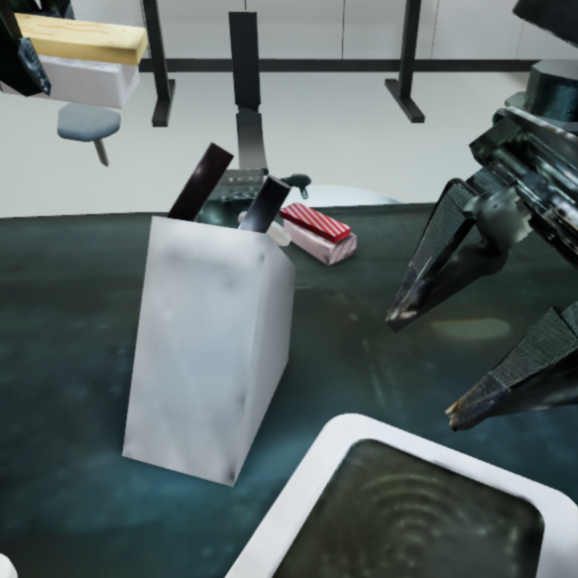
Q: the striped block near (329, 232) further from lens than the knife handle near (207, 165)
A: Yep
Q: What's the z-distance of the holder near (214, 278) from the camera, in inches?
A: About 13.6 inches
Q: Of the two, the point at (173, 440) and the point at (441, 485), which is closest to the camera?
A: The point at (441, 485)
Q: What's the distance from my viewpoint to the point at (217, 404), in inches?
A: About 13.7 inches
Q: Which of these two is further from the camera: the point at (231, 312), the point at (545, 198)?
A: The point at (231, 312)
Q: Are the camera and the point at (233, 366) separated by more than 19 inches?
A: Nope
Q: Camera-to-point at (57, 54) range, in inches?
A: About 12.3 inches
